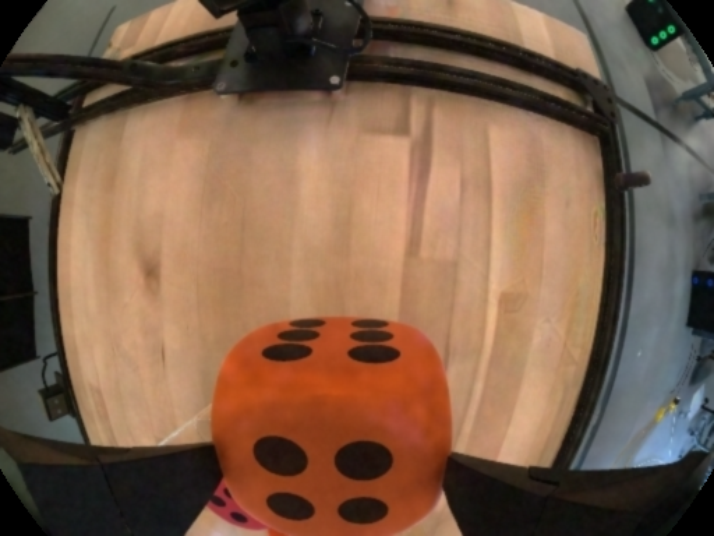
**Question:** From the camera, how far is the big orange die at (308,425)? Answer in a sentence.
**Answer:** The camera is 68 millimetres from the big orange die at (308,425).

**Question:** Between the point at (293,112) and the big orange die at (308,425), what's the distance? Tell me briefly.
**Answer:** Approximately 249 millimetres.

**Question:** Depth of the point at (421,317) from the viewer? Answer in a sentence.
**Answer:** It's 237 millimetres away.

**Question:** Can you tell how far the point at (110,408) is from the camera? Answer in a sentence.
**Answer:** It's about 249 millimetres away.

**Question:** Estimate the distance from the camera to the point at (293,112). Tell me briefly.
**Answer:** Looks like 228 millimetres.

